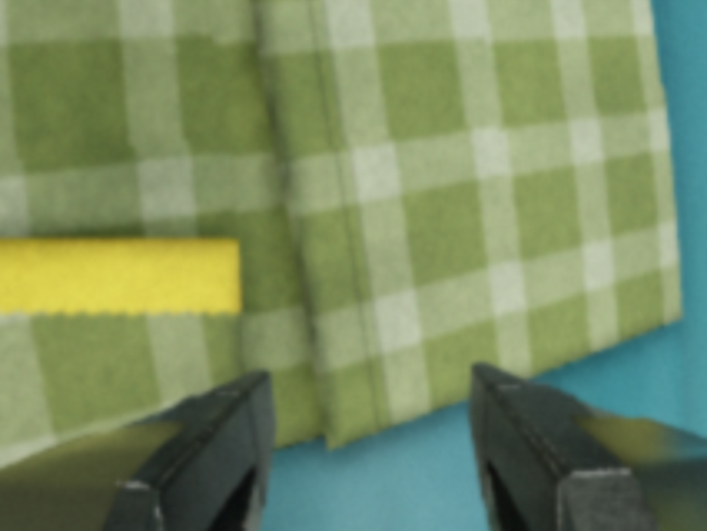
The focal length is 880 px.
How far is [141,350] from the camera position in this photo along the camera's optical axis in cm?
19.4

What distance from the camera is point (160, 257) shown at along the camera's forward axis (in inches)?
7.68

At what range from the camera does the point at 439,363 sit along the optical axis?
0.240 metres

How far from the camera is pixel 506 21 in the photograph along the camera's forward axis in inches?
9.64

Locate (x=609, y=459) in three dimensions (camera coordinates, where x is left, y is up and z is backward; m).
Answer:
(-0.029, -0.022, -0.095)

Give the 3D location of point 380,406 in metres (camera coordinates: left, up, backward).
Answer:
(-0.007, -0.037, -0.230)

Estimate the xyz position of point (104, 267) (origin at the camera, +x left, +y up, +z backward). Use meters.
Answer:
(0.055, 0.000, -0.188)

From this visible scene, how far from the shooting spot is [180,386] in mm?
200

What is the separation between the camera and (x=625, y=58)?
274 mm

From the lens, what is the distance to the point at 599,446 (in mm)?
100

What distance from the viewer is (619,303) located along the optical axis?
0.279m

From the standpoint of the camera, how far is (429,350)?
0.238 meters
